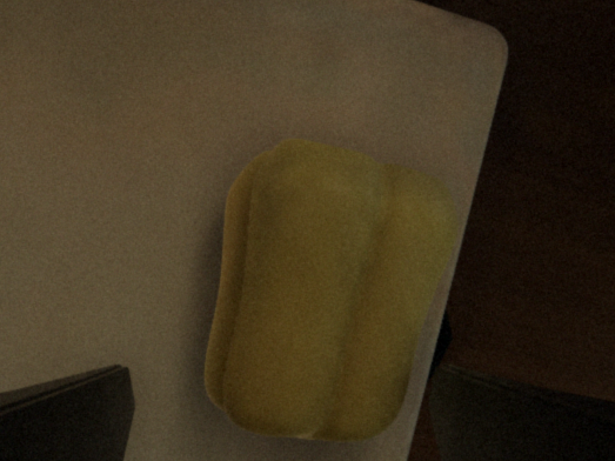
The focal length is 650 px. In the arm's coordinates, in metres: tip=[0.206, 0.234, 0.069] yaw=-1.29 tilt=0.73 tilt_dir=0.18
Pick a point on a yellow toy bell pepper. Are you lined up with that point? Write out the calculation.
Yellow toy bell pepper: pixel (340, 234)
Spot straight below the gripper: (272, 370)
Error right in the image ≈ 0.009 m
Error up in the image ≈ 0.028 m
Image right, in the arm's axes = (cos(yaw), sin(yaw)) = (cos(-1.29), sin(-1.29)) = (0.277, -0.961)
Image up, in the arm's axes = (-sin(yaw), cos(yaw)) = (0.961, 0.277)
Move = error right * image right + error up * image up = 0.009 * (0.277, -0.961) + 0.028 * (0.961, 0.277) = (0.029, -0.001) m
Target = tip + move = (0.206, 0.234) + (0.029, -0.001) = (0.235, 0.233) m
Distance to move = sqrt(0.029^2 + (-0.001)^2) = 0.029 m
Lined up (within 0.02 m)? 0.029 >= 0.02, so no
